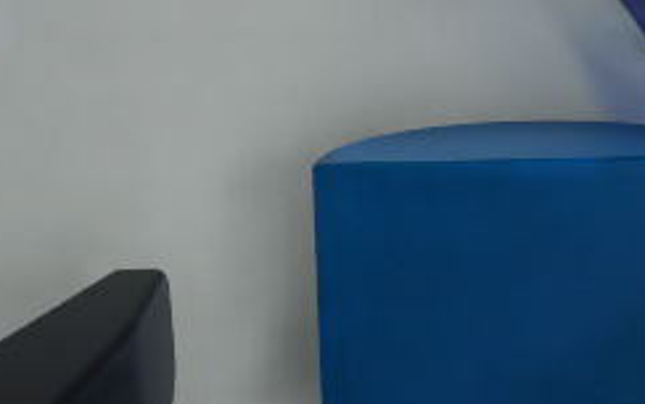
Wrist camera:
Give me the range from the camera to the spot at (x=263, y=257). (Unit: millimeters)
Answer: 127 millimeters.
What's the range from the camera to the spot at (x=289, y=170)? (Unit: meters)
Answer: 0.125 meters.
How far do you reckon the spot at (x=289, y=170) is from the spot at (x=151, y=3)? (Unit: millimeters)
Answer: 20 millimeters.
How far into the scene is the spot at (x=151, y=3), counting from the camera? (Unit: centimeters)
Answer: 12.1 centimeters.
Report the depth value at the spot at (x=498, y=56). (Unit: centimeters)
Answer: 12.4 centimeters.
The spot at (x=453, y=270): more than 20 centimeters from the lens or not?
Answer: No.
